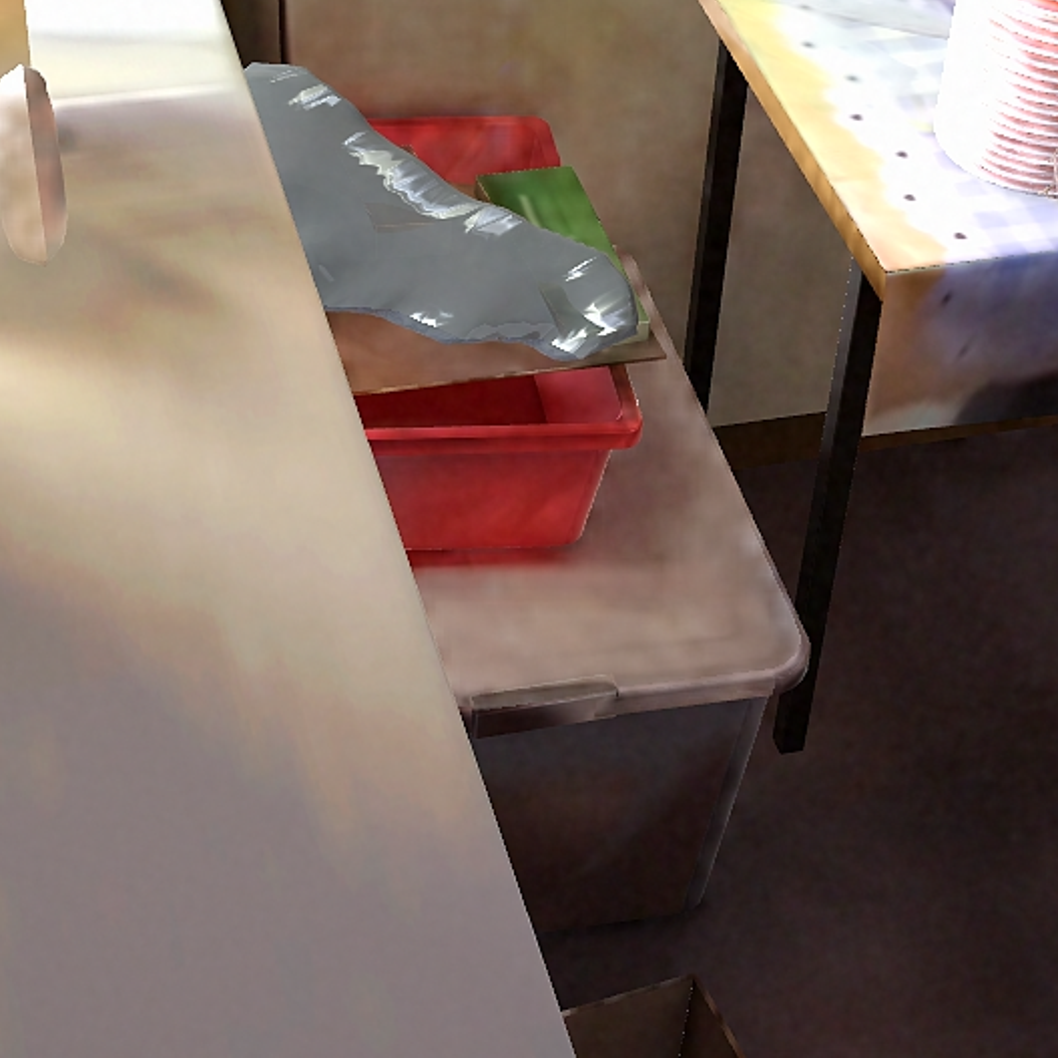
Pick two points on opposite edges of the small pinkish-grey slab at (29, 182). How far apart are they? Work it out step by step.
Real span ~ 10.0 cm
Edges: (17, 66), (39, 264)
Span in the image = sqrt((39 - 17)**2 + (264 - 66)**2) = 199 px
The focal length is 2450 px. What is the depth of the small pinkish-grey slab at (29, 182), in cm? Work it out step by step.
Depth = focal length * real span / span in the image = 2450 * 10.0 / 199 = 123.1 cm
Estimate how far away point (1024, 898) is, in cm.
226.4
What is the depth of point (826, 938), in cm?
222.3
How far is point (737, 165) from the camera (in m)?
2.345
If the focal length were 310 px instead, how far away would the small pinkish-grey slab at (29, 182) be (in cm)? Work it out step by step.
Depth = focal length * real span / span in the image = 310 * 10.0 / 199 = 15.6 cm
